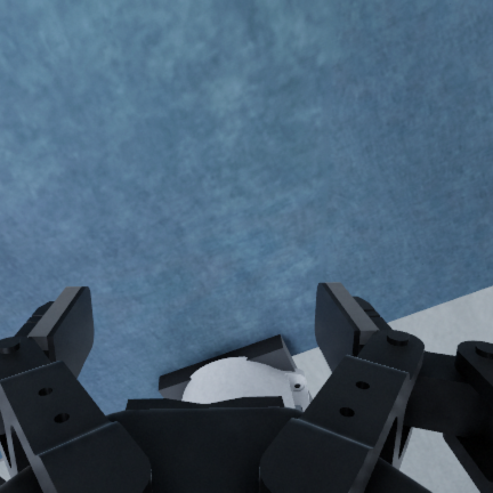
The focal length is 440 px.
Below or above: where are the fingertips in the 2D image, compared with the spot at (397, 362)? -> In the 2D image, the fingertips are above the spot at (397, 362).
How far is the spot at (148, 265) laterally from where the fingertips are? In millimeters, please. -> Should be 61 millimeters left.
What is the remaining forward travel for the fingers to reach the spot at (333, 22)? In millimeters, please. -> I'd say 266 millimeters.
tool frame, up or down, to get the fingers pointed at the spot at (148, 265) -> For pointing at the spot at (148, 265), the required vertical shift in the tool frame is down.
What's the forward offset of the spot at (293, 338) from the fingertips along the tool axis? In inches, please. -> I'd say 14.0 inches.
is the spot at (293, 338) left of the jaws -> No.
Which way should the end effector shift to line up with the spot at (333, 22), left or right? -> Going by the photo, right.
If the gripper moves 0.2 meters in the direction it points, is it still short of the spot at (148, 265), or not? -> Yes.
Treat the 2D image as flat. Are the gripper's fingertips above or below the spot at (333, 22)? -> In the 2D image, the gripper's fingertips are below the spot at (333, 22).
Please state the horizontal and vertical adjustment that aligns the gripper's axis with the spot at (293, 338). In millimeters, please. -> Move the gripper 113 millimeters right and 209 millimeters down.
